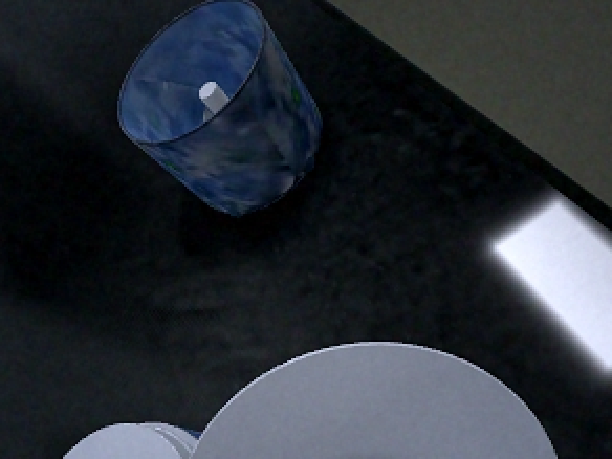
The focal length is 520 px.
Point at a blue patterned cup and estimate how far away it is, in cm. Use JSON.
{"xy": [250, 147], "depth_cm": 25.1}
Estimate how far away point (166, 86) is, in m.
0.30
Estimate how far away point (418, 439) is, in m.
0.11
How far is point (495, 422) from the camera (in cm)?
10.8
